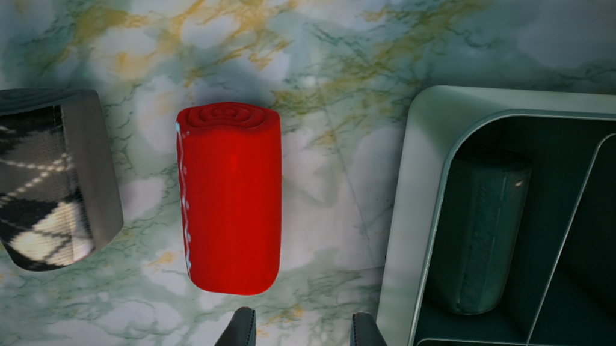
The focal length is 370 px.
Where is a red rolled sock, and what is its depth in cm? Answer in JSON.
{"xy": [222, 215], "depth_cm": 17.1}
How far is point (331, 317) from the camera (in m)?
0.260
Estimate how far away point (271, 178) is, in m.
0.179
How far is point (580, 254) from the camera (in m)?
0.222
